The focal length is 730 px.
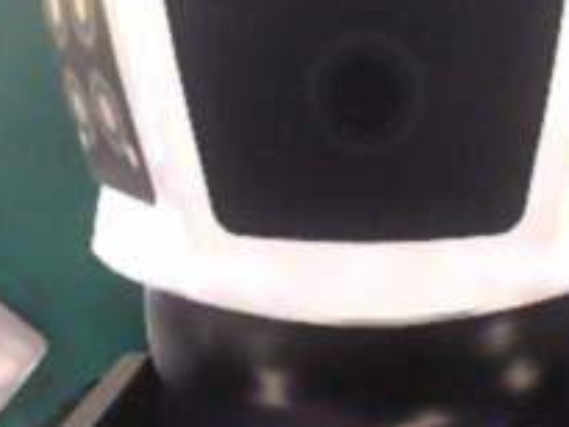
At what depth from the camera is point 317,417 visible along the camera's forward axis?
0.334ft

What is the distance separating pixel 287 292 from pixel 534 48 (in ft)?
0.138

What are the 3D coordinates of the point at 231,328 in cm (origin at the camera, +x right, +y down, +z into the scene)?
(-0.7, 1.6, 10.5)

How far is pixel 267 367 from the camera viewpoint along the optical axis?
10.3 cm

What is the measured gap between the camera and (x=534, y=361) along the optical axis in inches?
3.99

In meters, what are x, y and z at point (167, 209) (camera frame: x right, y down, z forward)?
(-0.015, -0.001, 0.103)

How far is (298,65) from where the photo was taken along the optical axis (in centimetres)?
8.0

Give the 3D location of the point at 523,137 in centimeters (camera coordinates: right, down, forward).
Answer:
(2.8, -0.9, 8.2)

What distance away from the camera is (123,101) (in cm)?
9.7

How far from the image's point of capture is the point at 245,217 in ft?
0.299

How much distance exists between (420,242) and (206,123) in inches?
1.16

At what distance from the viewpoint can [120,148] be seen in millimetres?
104

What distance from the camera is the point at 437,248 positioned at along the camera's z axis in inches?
3.53

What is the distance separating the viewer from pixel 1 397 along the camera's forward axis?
0.253 meters
